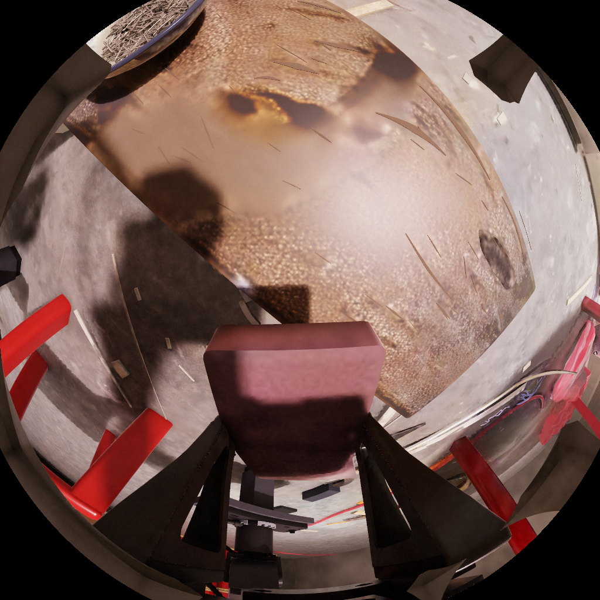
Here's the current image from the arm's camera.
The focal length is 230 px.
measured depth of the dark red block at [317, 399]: 7.3 centimeters
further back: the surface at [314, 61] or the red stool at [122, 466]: The red stool at [122, 466]
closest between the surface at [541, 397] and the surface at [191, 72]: The surface at [191, 72]
